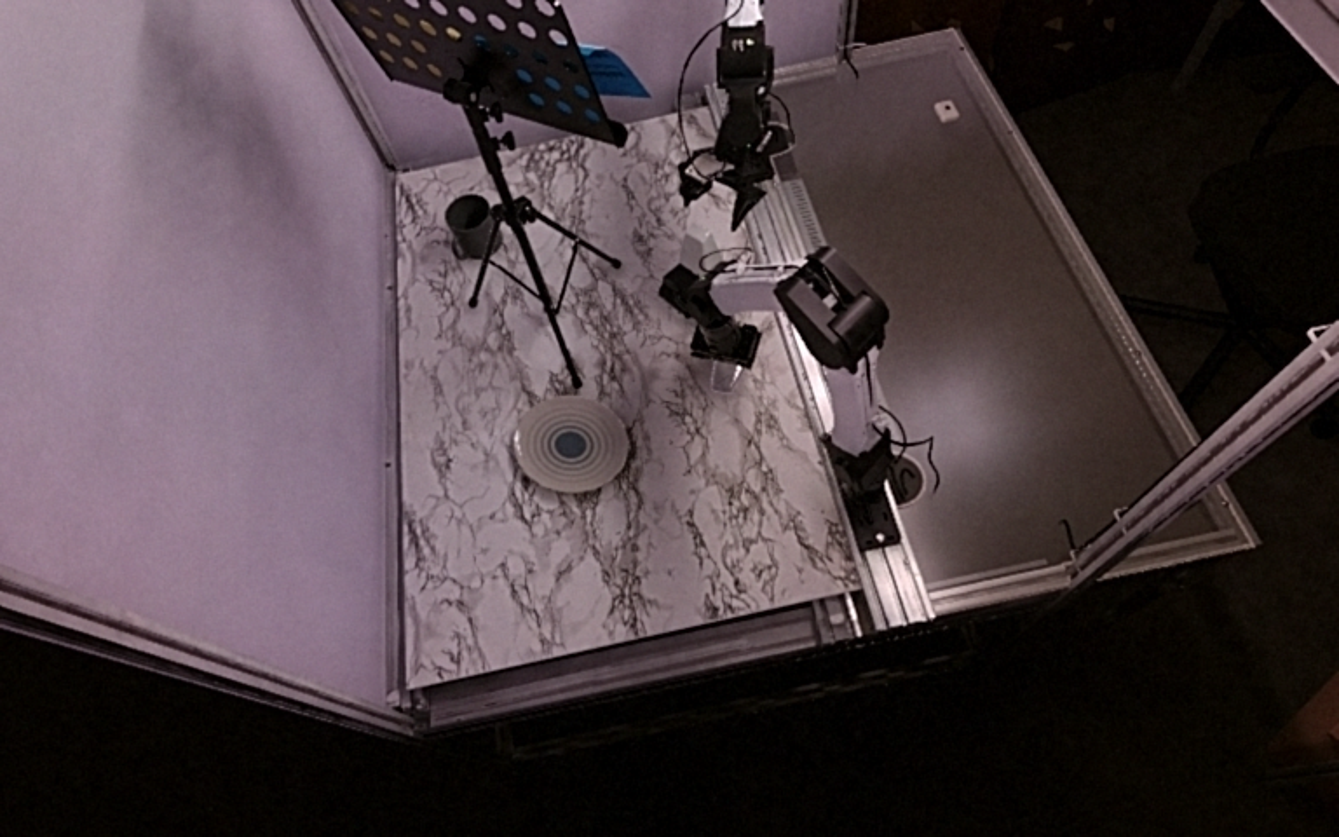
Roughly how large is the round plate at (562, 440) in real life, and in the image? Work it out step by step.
Real span ≈ 20.1 cm
Edge pixels: (512, 444), (627, 444)
Span in pixels = 627 − 512 = 115 px
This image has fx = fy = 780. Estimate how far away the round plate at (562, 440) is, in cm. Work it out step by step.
Depth = focal length × real span / span in pixels = 780 × 20.1 / 115 = 136.3 cm
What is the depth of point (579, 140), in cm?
170.9
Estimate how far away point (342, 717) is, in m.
1.009
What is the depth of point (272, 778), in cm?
186.7
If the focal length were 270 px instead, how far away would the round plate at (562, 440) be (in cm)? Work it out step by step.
Depth = focal length × real span / span in pixels = 270 × 20.1 / 115 = 47.2 cm
